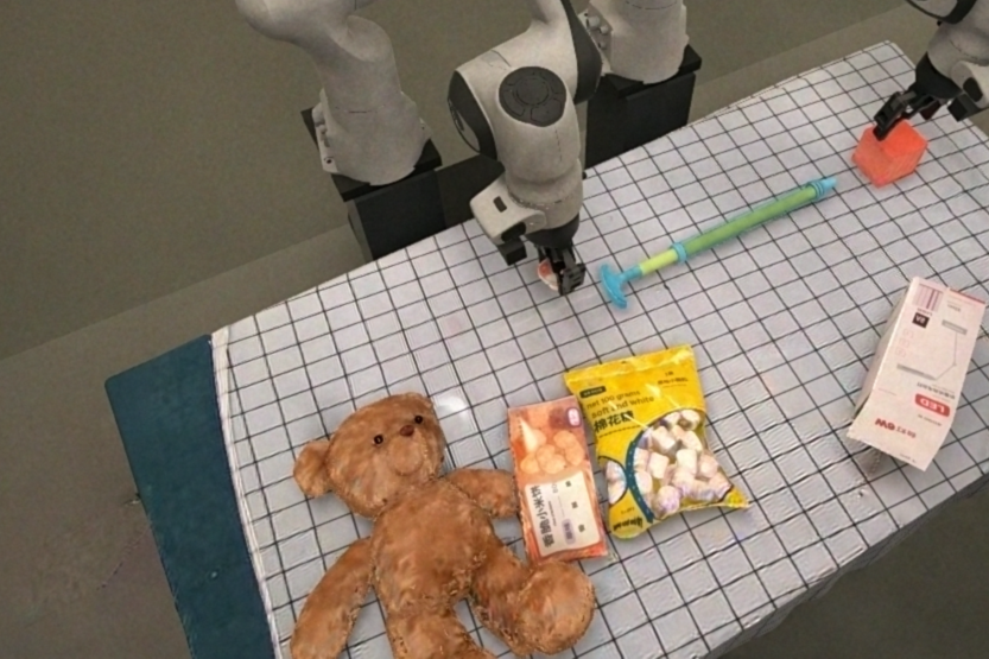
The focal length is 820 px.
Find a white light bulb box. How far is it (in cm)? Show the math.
Location: (917, 386)
Opposite edges: (873, 355), (961, 388)
Size in pixels = √((961 - 873)² + (388 - 355)²) = 94 px
Actual size ≈ 12.5 cm
Distance from the camera = focal length · actual size / size in pixels = 820 · 12.5 / 94 = 109.0 cm
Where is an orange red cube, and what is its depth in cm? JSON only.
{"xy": [902, 147], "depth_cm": 126.3}
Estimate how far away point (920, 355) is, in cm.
104.9
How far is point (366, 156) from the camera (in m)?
1.257
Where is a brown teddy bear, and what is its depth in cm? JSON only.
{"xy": [433, 558], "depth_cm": 92.1}
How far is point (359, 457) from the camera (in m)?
0.974
